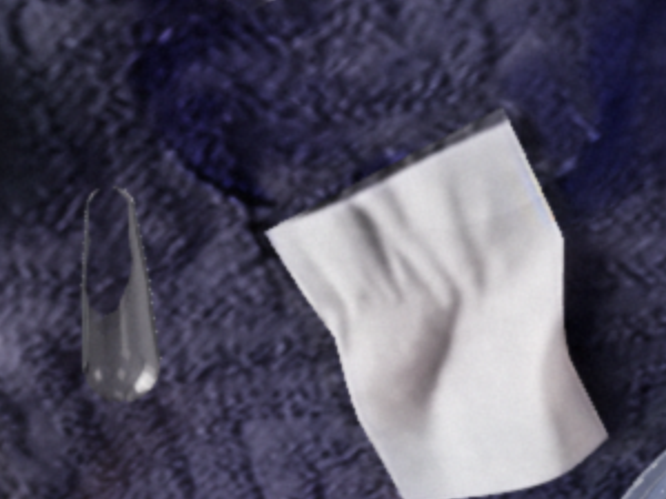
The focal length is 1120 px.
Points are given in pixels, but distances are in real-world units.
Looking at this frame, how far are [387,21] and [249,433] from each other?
7.1 cm

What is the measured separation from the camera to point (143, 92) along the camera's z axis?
0.135 m

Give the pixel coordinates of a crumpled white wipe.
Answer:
[445, 287]

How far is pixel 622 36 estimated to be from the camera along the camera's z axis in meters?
0.141

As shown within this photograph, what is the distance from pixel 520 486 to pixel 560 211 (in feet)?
0.151

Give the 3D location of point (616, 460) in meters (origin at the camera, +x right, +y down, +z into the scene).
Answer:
(0.045, 0.034, 0.182)

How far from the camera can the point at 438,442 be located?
0.170 m

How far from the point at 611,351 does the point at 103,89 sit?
83mm

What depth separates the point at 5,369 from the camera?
6.13 inches

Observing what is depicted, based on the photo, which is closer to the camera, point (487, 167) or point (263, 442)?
point (487, 167)

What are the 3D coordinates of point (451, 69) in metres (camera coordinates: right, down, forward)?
(0.014, -0.022, 0.139)

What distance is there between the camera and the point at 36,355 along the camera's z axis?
0.154 m

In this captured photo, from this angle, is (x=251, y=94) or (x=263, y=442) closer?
(x=251, y=94)

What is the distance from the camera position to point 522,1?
0.444 ft

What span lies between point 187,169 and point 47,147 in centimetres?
1.8

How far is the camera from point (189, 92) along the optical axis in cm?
13.9

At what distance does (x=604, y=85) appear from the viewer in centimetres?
14.3

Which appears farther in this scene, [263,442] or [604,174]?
[263,442]
